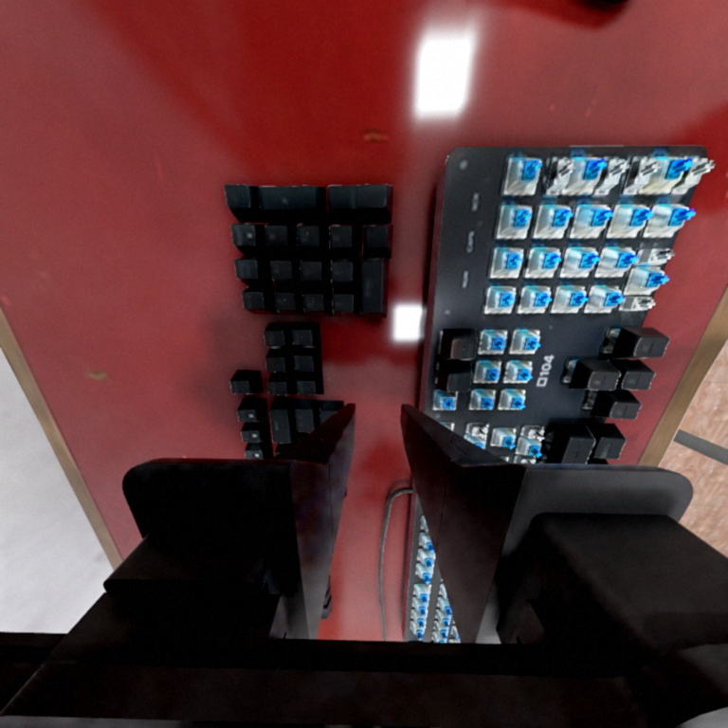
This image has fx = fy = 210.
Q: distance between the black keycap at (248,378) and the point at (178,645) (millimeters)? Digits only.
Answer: 139
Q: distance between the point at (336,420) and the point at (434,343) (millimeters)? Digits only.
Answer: 78
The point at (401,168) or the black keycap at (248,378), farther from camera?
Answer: black keycap at (248,378)
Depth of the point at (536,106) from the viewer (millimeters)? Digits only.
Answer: 107
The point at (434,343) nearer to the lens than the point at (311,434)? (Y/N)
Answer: N
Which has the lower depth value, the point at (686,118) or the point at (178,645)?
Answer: point at (178,645)
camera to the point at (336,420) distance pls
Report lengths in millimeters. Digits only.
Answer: 83
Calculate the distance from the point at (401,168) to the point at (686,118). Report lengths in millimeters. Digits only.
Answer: 142
